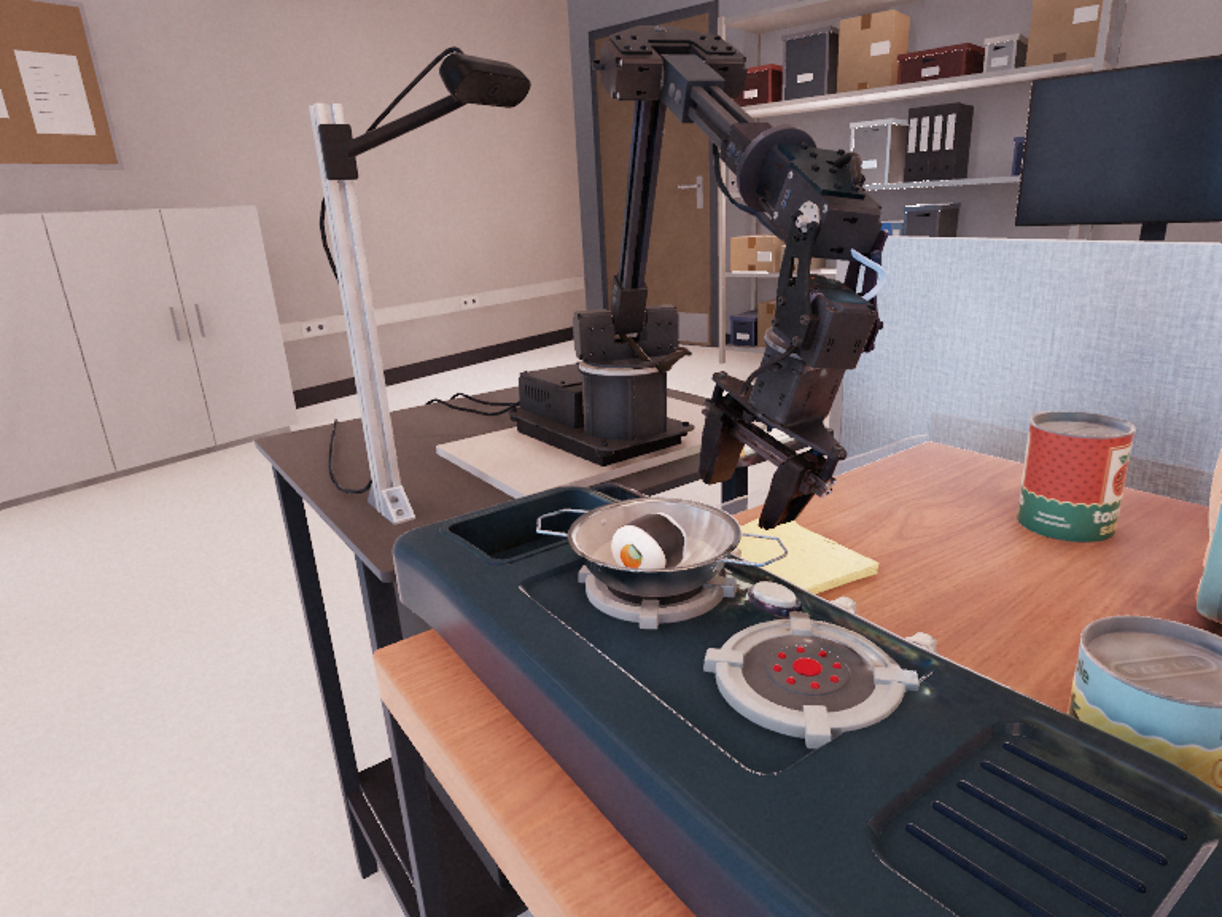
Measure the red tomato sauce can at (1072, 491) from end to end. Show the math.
Real size ≈ 10.3 cm
Edge pixels: (1066, 541), (1084, 412)
Size in the image = √((1084 - 1066)² + (541 - 412)²) = 130 px
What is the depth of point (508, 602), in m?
0.406
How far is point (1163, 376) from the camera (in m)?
0.641
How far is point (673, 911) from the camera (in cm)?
27.3
